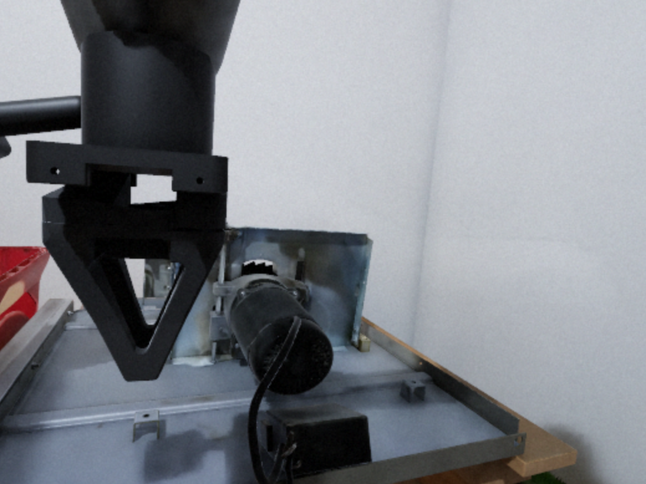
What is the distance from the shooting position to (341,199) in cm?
122.0

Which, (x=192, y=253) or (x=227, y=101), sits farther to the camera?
(x=227, y=101)

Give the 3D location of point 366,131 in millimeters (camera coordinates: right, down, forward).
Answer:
(134, -376, 1221)

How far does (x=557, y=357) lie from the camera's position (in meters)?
0.991

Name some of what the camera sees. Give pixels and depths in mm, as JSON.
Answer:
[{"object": "thick black cable", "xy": [253, 414], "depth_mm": 272}, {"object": "black switch box", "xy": [342, 443], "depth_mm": 346}]

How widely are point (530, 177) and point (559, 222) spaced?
14.4 cm

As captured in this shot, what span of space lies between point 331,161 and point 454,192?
435 mm

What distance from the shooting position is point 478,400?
526mm

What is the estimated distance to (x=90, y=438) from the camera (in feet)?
1.164

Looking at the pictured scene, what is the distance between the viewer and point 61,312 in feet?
1.976

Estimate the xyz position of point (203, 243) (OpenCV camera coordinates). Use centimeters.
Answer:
(-4.9, 0.0, 13.6)

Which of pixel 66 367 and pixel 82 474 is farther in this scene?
pixel 66 367

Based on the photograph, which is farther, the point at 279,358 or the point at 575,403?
the point at 575,403

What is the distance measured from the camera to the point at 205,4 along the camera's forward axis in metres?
0.133

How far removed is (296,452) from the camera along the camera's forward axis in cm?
32.5

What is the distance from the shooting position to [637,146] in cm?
84.6

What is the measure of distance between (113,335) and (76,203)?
6.0 centimetres

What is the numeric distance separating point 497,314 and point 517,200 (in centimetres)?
33.4
